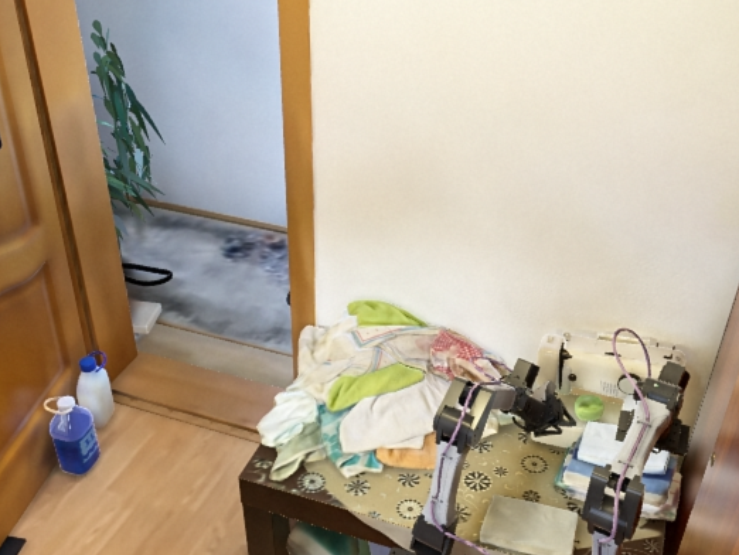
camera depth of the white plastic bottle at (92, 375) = 2.84 meters.
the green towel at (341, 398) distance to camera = 2.20 meters.
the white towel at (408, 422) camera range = 2.21 meters.
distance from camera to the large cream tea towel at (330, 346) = 2.30 meters.
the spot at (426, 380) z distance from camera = 2.30 meters.
